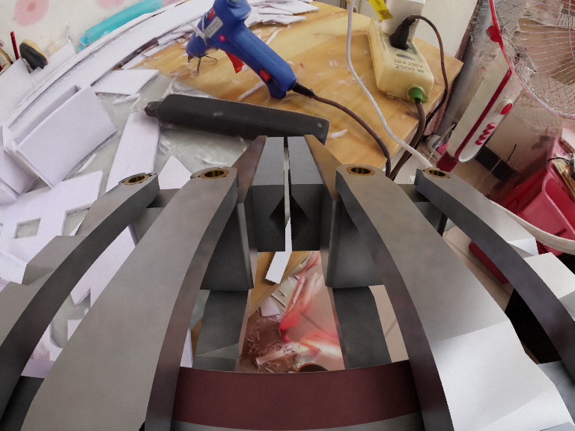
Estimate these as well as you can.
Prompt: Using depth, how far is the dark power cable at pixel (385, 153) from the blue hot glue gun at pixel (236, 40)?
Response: 15.4 centimeters

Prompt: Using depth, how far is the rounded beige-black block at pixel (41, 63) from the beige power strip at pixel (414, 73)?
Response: 50.7 centimeters

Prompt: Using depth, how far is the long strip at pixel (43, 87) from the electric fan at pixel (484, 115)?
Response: 75.8 centimeters

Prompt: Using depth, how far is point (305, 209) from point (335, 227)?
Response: 1.4 centimeters

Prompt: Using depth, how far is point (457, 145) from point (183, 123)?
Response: 56.0 centimeters

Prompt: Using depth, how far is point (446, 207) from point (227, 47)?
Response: 22.4 centimeters

